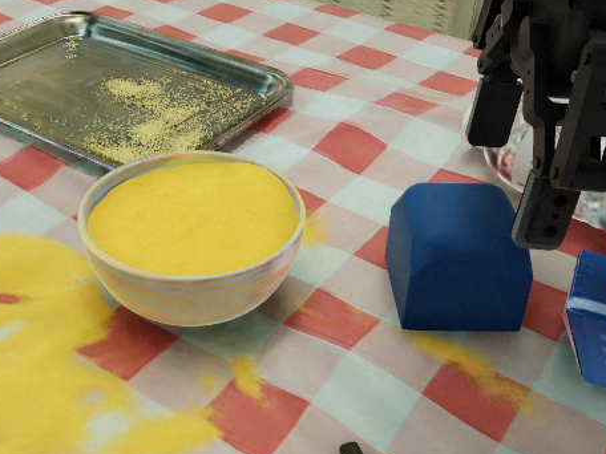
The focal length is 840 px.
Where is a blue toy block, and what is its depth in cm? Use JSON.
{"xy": [461, 248], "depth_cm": 40.9}
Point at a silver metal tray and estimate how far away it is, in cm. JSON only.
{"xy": [198, 116], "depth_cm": 61.9}
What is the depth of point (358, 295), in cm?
45.5
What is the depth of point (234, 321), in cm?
43.1
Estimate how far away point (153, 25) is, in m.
0.76
